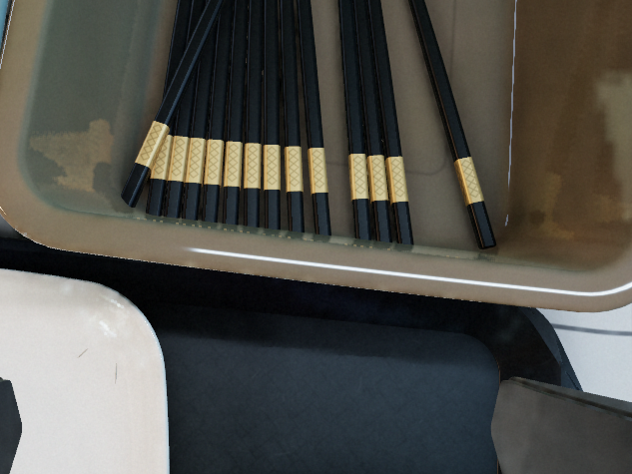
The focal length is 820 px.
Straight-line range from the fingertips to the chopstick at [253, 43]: 0.262 m.
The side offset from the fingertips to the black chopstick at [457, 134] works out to 0.084 m right.
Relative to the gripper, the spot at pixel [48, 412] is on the left.
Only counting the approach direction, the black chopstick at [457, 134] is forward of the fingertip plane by 0.223 m.
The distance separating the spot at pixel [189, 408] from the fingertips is 0.217 m.
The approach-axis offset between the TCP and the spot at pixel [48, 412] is 0.133 m.
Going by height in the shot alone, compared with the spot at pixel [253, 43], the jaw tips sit lower.
